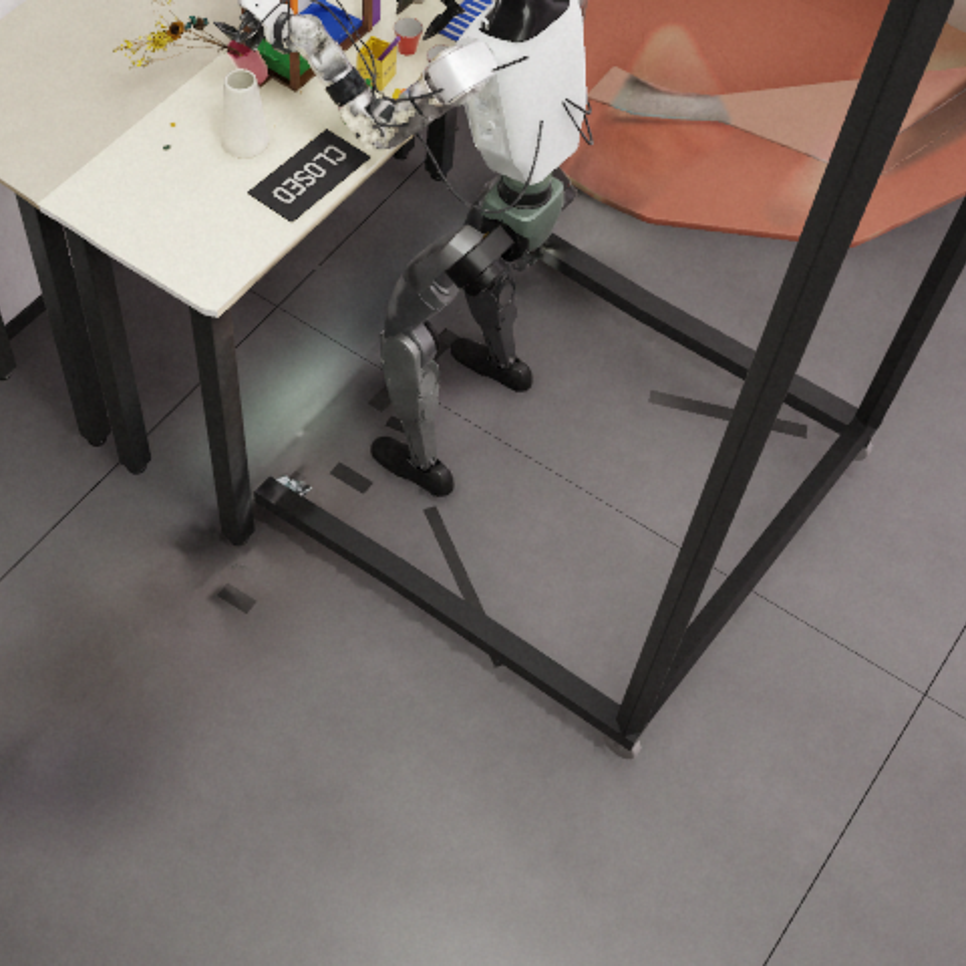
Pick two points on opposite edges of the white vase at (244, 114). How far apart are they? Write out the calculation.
Physical size ≈ 14.8 cm
Opposite edges: (244, 70), (244, 158)
Size in the image = 158 - 70 = 88 px
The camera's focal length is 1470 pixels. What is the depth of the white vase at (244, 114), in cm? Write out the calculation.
Distance from the camera = focal length * physical size / size in the image = 1470 * 14.8 / 88 = 247.2 cm
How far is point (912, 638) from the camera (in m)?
2.91
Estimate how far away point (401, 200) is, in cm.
355.2
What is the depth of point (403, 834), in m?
2.69
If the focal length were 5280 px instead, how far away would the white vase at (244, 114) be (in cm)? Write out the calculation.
Distance from the camera = focal length * physical size / size in the image = 5280 * 14.8 / 88 = 888.0 cm
